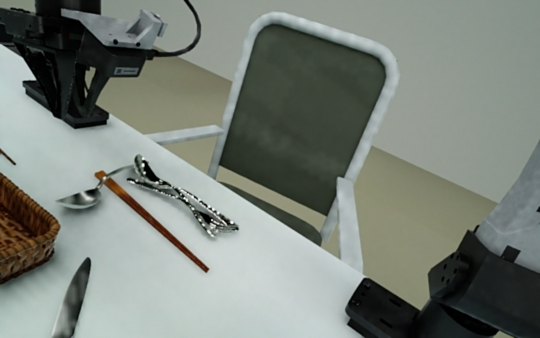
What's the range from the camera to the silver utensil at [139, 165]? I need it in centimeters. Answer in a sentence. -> The silver utensil at [139, 165] has a depth from the camera of 51.9 centimeters.
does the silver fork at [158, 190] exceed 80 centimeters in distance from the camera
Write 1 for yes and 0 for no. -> 0
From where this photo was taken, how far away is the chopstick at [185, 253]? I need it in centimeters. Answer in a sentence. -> The z-distance from the camera to the chopstick at [185, 253] is 40.8 centimeters.
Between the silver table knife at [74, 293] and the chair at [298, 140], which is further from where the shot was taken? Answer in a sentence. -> For the chair at [298, 140] versus the silver table knife at [74, 293], the deeper object is the chair.
